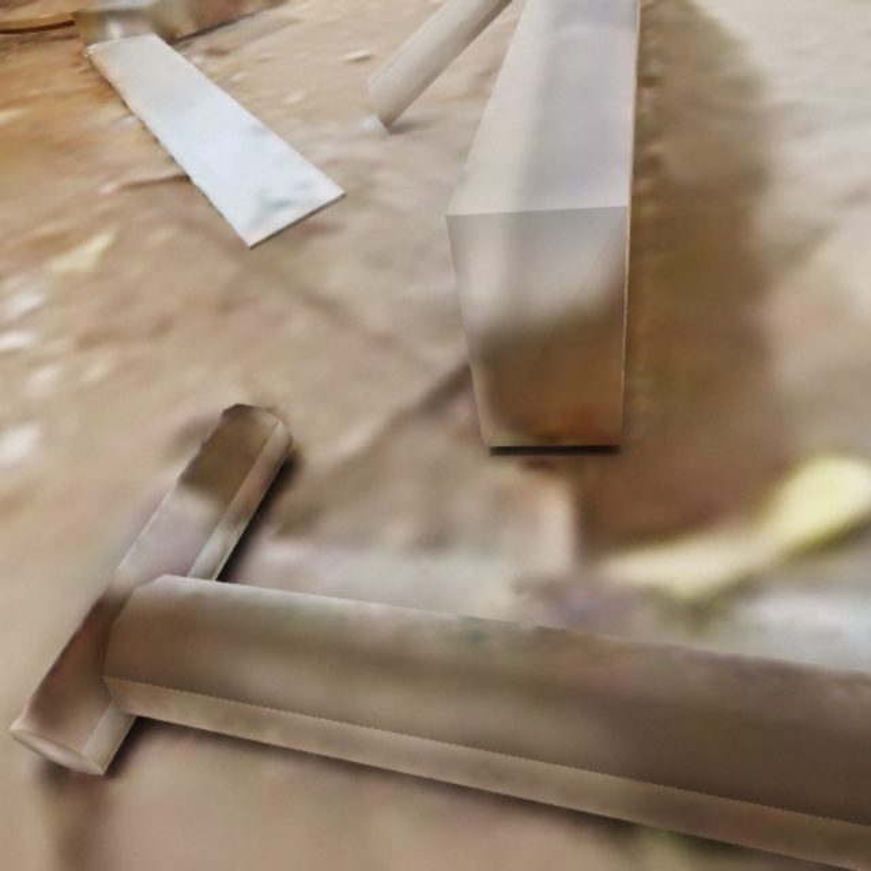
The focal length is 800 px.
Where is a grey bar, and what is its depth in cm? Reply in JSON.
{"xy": [574, 210], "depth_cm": 13.1}
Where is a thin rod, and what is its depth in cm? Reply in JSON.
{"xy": [455, 15], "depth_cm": 26.8}
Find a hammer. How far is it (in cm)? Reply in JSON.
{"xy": [769, 746], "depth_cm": 10.5}
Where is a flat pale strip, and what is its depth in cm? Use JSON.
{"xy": [120, 31], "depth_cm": 44.8}
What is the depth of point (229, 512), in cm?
17.3
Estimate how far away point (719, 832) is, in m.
0.109
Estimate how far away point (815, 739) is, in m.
0.104
